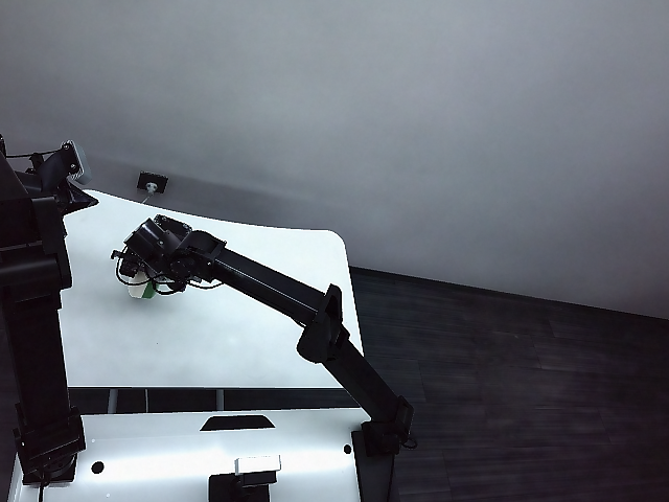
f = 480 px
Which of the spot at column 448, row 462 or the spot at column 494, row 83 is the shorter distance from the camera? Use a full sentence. Between the spot at column 448, row 462 and the spot at column 494, row 83, the one that comes first in depth is the spot at column 494, row 83.
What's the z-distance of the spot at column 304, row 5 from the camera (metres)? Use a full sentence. The z-distance from the camera to the spot at column 304, row 5 is 1.12 meters.
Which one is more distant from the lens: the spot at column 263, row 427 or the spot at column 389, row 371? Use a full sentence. In this photo, of the spot at column 263, row 427 and the spot at column 389, row 371, the more distant one is the spot at column 389, row 371.
